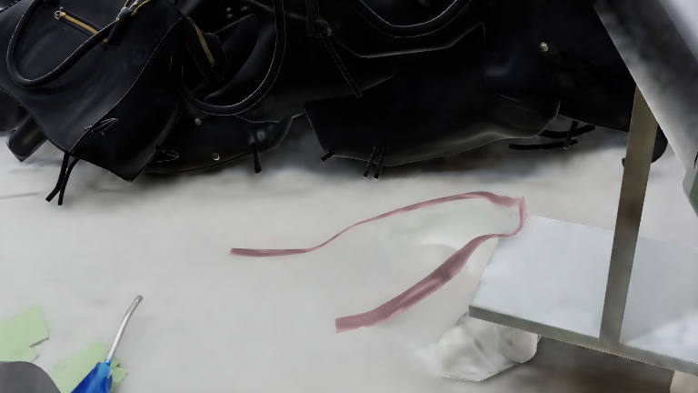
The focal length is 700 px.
Question: Distance of the spot at pixel x=617, y=246 relative to the blue air blow gun near x=100, y=375 in millimeters? Number only.
Answer: 448

Question: What's the z-distance of the blue air blow gun near x=100, y=375 from the camera in millimeters? Number only.
Answer: 626

Question: Compared with the spot at pixel x=617, y=246, is the clear plastic packaging near x=473, y=347 farther from the camera? (Y/N)
Answer: Y

